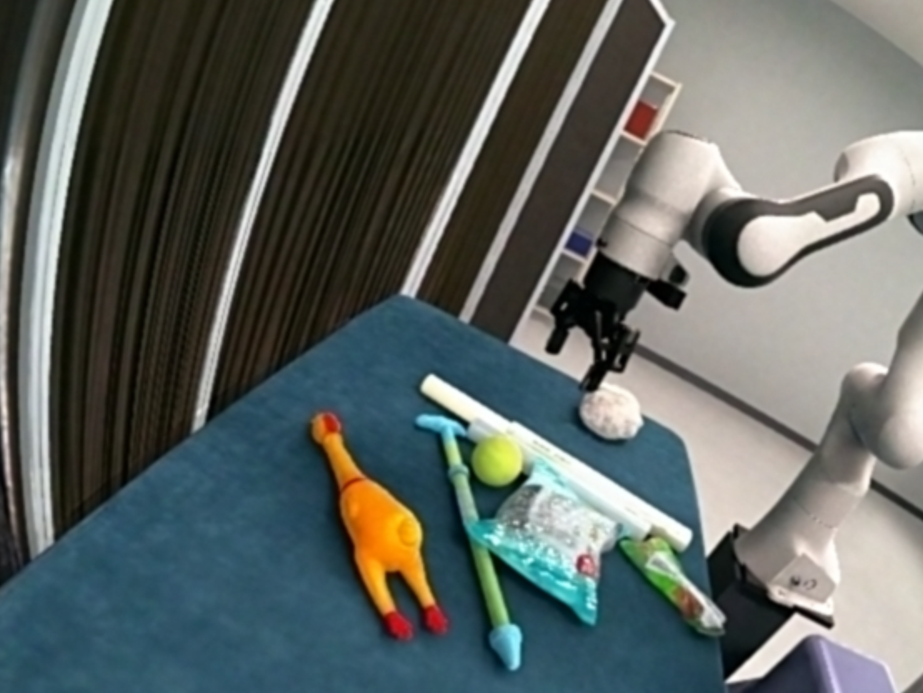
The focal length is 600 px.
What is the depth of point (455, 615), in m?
0.598
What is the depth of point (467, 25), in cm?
94.3
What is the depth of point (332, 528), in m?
0.629
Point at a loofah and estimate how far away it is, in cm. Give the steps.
Pixel: (607, 422)
Edge pixels: (598, 433), (626, 391)
Apparent size = √((626 − 598)² + (433 − 391)²) = 50 px
Real size ≈ 9.5 cm
Distance from the camera = focal length × real size / apparent size = 600 × 9.5 / 50 = 114.0 cm
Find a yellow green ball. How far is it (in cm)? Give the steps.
Pixel: (505, 455)
Edge pixels: (471, 461), (521, 461)
Apparent size = 521 − 471 = 50 px
Real size ≈ 6.6 cm
Distance from the camera = focal length × real size / apparent size = 600 × 6.6 / 50 = 79.2 cm
